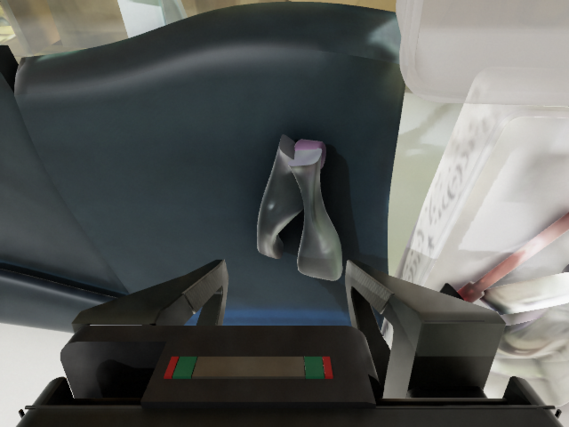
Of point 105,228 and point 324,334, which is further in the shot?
point 105,228

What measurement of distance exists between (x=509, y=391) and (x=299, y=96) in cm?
12.8

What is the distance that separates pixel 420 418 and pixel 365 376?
11mm

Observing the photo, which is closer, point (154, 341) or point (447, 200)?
point (154, 341)

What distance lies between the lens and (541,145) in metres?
0.176

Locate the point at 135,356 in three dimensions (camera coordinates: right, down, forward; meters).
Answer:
(-0.034, 0.033, 0.074)

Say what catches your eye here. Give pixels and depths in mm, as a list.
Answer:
- thin red rod (554,232): 204 mm

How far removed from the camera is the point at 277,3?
0.145 meters

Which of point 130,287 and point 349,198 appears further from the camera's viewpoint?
point 130,287

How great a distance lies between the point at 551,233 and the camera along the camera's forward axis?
0.671 feet

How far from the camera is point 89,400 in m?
0.067

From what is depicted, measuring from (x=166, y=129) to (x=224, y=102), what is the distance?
3.6 cm

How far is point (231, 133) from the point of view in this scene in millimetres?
165

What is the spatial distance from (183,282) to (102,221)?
14.2 cm

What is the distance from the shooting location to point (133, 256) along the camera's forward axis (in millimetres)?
241

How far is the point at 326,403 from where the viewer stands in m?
0.060

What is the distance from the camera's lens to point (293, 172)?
14.7 cm

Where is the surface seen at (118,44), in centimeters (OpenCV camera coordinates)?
(-8.2, -8.3, 16.1)
